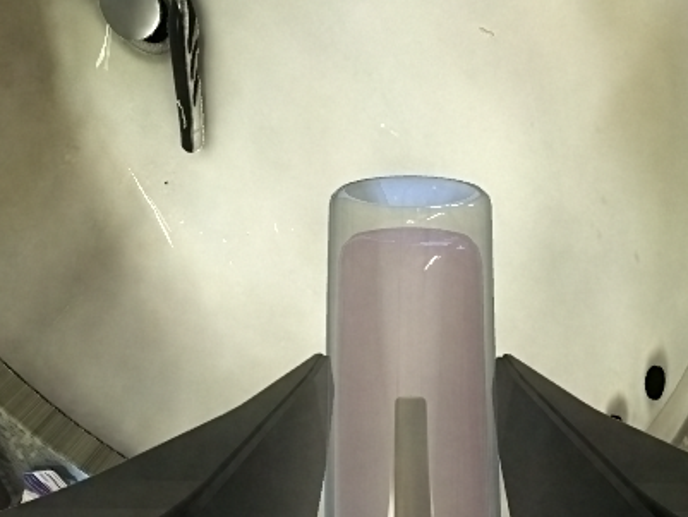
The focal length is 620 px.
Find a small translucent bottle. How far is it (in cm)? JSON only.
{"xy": [405, 237], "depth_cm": 10.6}
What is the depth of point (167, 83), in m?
0.358
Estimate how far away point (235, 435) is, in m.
0.066
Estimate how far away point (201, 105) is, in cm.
34.9
